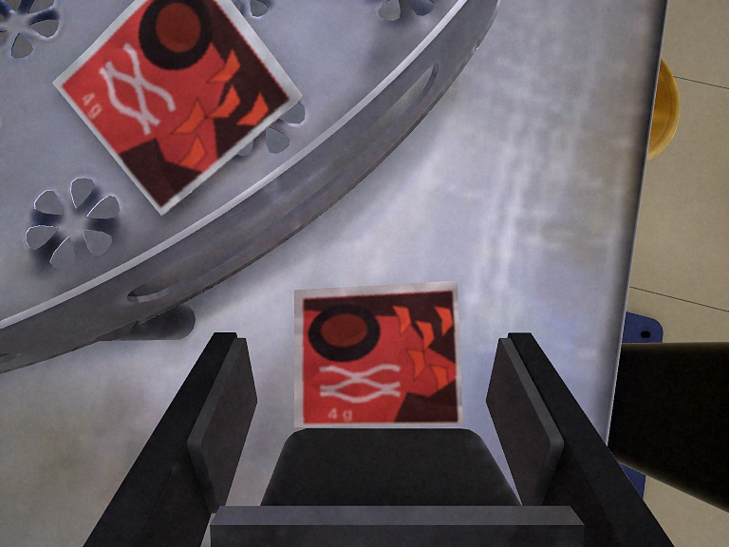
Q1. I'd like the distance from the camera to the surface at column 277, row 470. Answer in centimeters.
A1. 3.8 cm

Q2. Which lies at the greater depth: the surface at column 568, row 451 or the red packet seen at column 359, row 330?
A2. the red packet seen at column 359, row 330

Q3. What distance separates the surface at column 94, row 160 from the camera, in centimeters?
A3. 11.7 cm

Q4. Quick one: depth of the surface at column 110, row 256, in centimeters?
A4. 11.1 cm

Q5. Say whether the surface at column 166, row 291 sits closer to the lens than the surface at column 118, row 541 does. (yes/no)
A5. no

